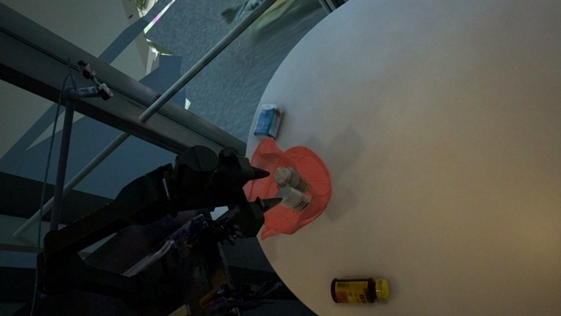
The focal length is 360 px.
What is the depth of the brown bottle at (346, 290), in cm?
73.6
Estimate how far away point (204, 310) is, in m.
0.926
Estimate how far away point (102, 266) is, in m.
1.197
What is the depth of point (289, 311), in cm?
194.1
